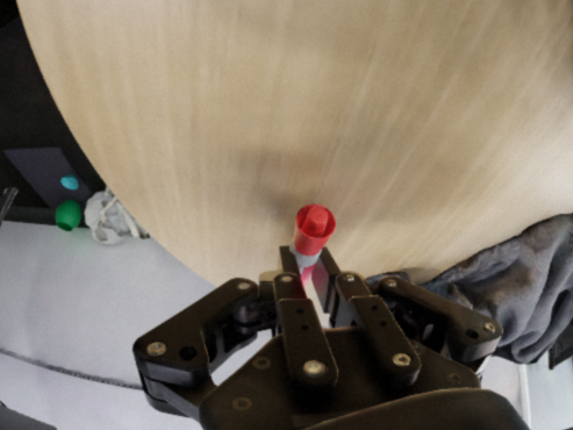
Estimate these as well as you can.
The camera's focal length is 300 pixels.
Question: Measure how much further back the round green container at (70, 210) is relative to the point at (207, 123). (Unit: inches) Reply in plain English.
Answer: My estimate is 45.2 in.

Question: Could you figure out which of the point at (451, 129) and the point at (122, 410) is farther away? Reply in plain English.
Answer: Looks like the point at (122, 410).

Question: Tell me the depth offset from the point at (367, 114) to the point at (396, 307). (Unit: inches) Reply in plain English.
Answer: My estimate is 0.9 in.

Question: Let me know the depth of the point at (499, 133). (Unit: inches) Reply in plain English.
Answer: About 4.5 in.

